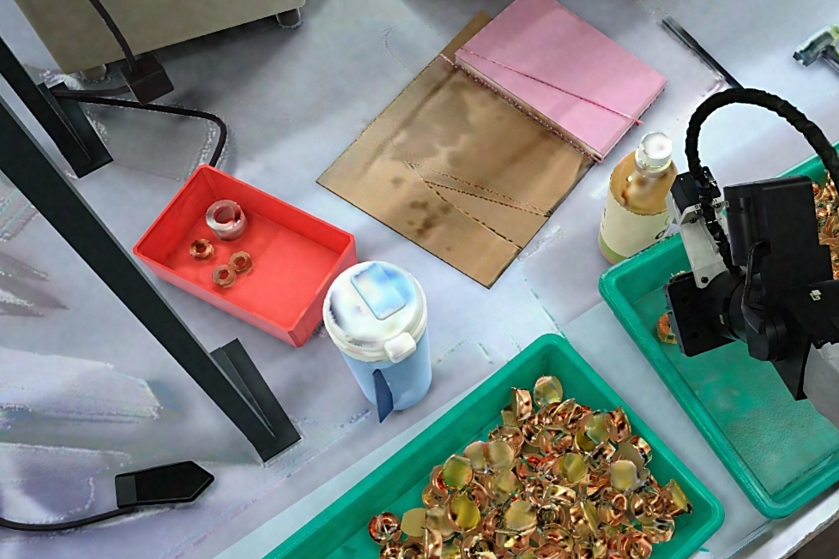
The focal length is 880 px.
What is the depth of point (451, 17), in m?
1.094
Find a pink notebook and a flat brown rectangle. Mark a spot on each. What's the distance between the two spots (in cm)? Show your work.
Pink notebook: at (597, 93), depth ≈ 103.1 cm
Flat brown rectangle: at (423, 163), depth ≈ 100.2 cm
Difference in the image plane ≈ 21.8 cm
Depth difference = 103.1 - 100.2 = 2.9 cm
Total distance = √(difference in the image plane² + depth difference²) = √(21.8² + 2.9²) = 22.0 cm
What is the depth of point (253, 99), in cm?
103.2
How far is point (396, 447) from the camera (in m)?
0.871
